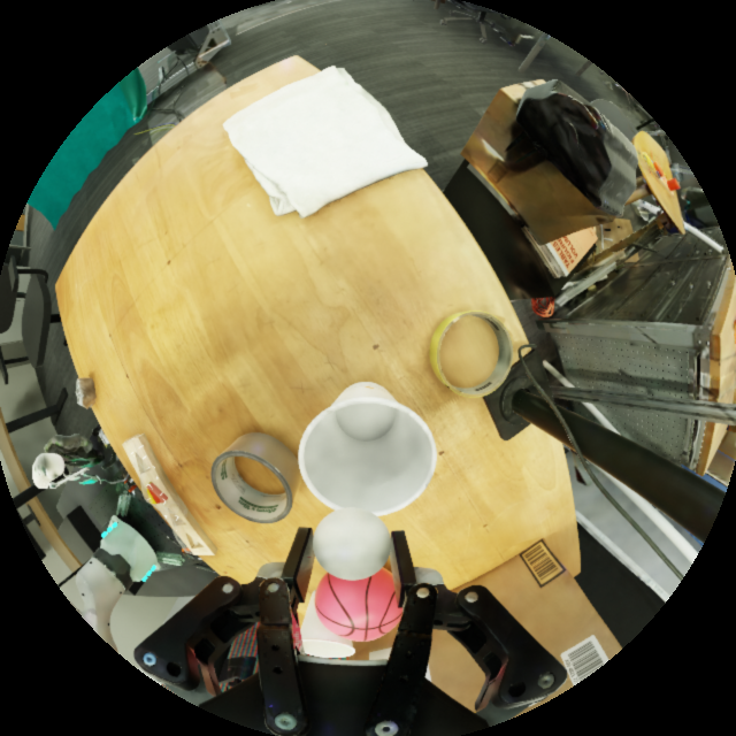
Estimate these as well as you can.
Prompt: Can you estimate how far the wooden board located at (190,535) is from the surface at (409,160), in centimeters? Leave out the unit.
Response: 57.1

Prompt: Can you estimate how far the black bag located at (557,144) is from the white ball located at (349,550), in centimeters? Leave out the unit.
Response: 52.3

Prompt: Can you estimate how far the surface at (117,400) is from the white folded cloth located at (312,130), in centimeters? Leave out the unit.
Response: 43.5

